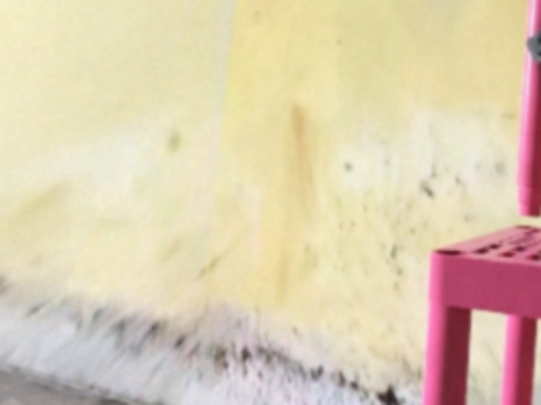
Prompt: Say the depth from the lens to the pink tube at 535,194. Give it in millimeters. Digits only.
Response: 554

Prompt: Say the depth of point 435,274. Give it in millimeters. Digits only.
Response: 401

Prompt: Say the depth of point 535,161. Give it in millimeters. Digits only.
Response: 551

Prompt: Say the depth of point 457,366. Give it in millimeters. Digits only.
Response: 400

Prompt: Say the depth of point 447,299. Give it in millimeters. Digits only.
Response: 396

